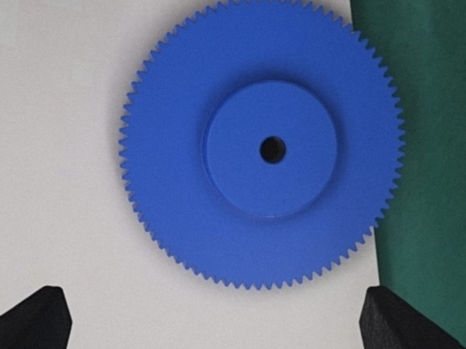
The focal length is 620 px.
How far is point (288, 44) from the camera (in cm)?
24.7
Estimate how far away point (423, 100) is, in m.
0.29
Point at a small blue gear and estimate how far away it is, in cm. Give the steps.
Location: (230, 100)
Opposite edges: (119, 150), (404, 133)
Apparent size = √((404 − 119)² + (150 − 133)²) = 286 px
Actual size ≈ 11.9 cm
Distance = focal length × actual size / apparent size = 620 × 11.9 / 286 = 25.8 cm
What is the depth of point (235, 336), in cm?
28.4
